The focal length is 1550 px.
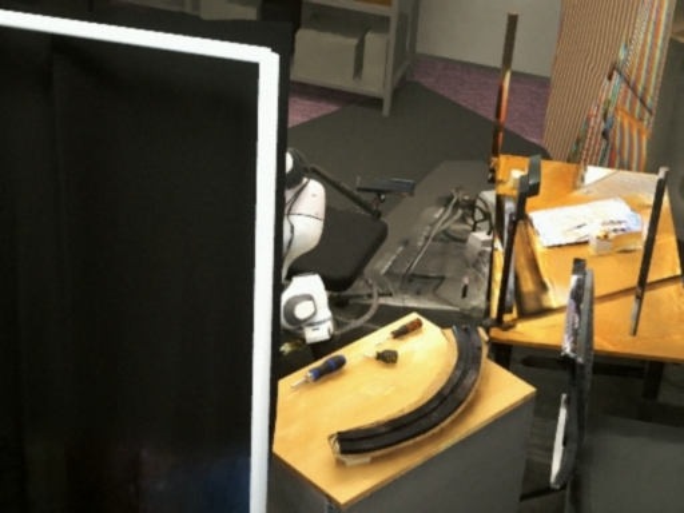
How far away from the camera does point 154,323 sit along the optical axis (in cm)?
321.2

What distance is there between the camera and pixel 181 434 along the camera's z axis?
333.6cm

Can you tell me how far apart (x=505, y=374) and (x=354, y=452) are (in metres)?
0.59

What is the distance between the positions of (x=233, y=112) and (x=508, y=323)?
6.184ft

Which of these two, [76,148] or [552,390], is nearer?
[76,148]

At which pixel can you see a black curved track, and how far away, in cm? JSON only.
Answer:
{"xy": [472, 345], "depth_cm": 412.4}

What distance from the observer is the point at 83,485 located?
3392mm

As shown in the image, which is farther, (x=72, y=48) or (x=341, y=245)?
(x=341, y=245)

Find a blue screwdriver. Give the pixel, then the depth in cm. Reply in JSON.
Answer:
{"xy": [323, 369], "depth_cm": 407.2}

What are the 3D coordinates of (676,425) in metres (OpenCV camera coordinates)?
(1.174, 0.593, 5.436)

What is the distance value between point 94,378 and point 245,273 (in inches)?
16.07

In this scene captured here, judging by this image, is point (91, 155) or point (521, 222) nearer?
point (91, 155)

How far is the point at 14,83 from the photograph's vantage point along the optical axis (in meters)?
2.93

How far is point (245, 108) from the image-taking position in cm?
294.2

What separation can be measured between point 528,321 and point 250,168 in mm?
1831

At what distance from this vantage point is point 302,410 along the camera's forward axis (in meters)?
3.97

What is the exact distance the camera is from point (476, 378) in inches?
157.74

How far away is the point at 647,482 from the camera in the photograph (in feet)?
14.52

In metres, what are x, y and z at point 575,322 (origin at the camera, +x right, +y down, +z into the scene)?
(0.620, 0.176, 4.117)
